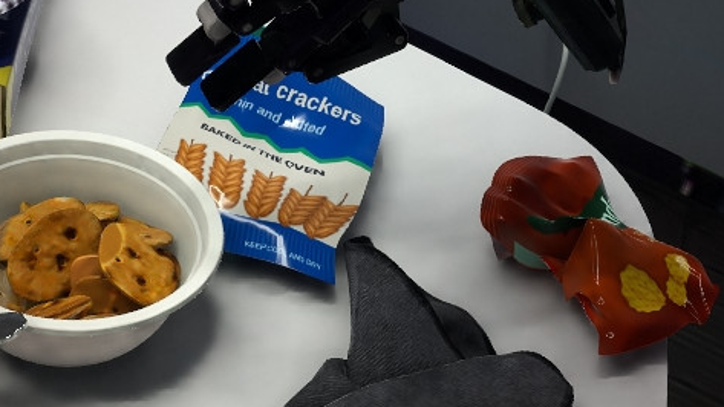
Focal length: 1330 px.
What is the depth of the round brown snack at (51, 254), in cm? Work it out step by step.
Physical span ≈ 5.6 cm
Edge pixels: (21, 296), (85, 209)
Span in pixels = √((85 - 21)² + (296 - 209)²) = 108 px
Distance from the camera = focal length · physical span / span in pixels = 1330 · 5.6 / 108 = 69.0 cm
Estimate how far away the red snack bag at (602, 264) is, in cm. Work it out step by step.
Physical span ≈ 14.6 cm
Edge pixels: (500, 165), (674, 333)
Span in pixels = √((674 - 500)² + (333 - 165)²) = 242 px
Distance from the camera = focal length · physical span / span in pixels = 1330 · 14.6 / 242 = 80.2 cm
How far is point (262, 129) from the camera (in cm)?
84.0
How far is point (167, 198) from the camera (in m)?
0.738
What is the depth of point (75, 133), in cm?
74.5
